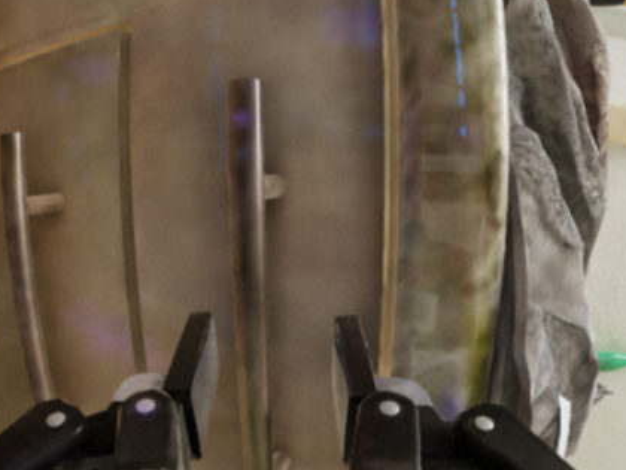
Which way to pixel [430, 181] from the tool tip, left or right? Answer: right
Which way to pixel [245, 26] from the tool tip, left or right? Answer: left
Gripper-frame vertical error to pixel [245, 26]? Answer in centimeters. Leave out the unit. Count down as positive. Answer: -9.4
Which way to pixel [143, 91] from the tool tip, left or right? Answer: left
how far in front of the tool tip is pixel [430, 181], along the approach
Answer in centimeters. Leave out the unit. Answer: 1.8
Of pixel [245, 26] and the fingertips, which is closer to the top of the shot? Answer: Pixel [245, 26].
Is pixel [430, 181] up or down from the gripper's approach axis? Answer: up
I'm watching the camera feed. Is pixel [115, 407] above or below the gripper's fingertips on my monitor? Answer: Below.
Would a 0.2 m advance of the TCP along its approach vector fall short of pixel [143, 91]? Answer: No.
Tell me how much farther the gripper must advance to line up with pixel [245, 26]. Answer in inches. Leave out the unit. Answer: 3.3
